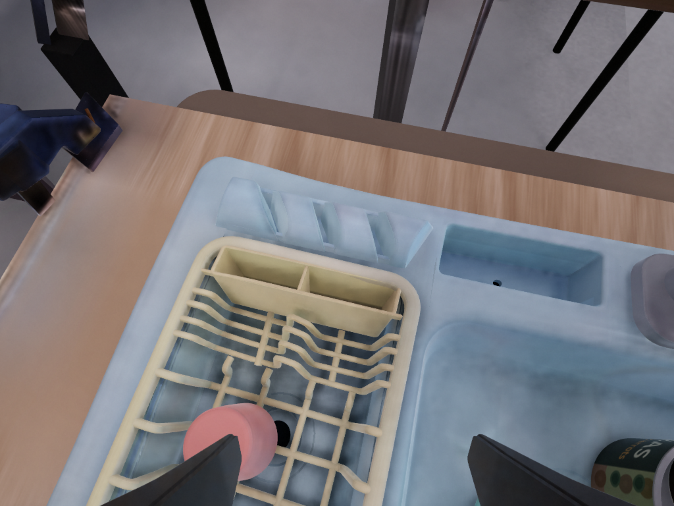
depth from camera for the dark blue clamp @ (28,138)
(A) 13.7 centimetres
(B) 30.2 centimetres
B
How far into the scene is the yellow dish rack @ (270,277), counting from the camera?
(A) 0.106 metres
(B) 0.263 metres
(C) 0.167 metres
B
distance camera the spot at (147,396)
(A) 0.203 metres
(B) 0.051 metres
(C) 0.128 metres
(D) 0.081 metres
A
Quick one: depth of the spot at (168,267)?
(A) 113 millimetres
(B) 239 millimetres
B
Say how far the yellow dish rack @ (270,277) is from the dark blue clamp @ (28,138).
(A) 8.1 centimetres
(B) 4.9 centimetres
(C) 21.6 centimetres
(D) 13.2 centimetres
C
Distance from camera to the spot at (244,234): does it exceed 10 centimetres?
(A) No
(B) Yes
B
